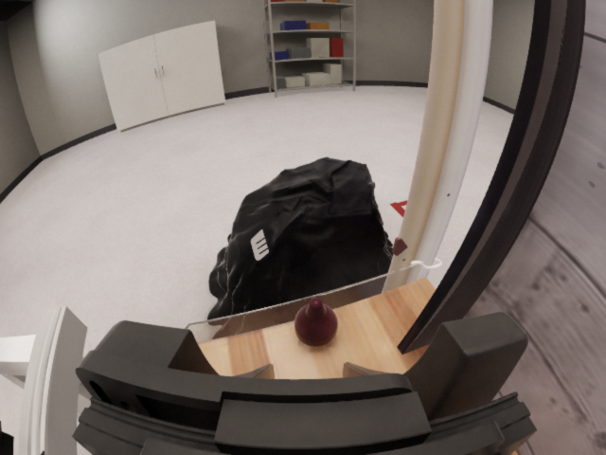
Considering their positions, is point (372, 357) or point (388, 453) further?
point (372, 357)

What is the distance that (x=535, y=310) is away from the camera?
9.2 cm

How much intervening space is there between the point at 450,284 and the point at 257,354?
0.449 ft

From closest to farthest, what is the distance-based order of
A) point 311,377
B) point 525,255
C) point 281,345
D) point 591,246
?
point 591,246 → point 525,255 → point 311,377 → point 281,345

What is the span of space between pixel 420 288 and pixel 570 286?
14.1 cm

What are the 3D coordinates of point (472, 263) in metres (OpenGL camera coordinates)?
(0.077, -0.017, -0.102)

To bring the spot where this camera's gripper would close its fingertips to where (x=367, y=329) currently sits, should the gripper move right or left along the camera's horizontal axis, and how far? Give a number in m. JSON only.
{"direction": "right", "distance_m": 0.046}

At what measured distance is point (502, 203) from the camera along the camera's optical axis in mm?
76

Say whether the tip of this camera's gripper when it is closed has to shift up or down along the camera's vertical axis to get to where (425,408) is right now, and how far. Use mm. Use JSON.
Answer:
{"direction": "up", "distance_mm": 42}

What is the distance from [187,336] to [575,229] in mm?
141

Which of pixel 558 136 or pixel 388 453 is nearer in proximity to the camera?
pixel 388 453

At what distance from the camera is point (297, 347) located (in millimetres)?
176

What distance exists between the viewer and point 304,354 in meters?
0.171

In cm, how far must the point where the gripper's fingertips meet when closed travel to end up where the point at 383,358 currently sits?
5.9

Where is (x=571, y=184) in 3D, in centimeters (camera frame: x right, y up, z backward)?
(11.1, 1.8, -6.6)

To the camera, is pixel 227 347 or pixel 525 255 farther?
pixel 227 347

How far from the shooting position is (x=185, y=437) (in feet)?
0.095

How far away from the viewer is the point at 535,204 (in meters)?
0.088

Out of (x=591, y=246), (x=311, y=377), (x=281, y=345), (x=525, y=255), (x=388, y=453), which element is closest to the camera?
(x=388, y=453)

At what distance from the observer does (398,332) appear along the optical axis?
179mm

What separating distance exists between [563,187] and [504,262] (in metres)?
0.056

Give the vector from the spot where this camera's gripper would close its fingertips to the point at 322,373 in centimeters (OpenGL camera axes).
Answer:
(1.0, -1.4, -1.8)

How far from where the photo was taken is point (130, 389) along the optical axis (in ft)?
0.099

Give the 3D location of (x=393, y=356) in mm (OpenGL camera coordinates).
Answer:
(65, -93, -164)

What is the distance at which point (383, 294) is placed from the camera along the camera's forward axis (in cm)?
20.7

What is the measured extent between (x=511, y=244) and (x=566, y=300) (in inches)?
1.67
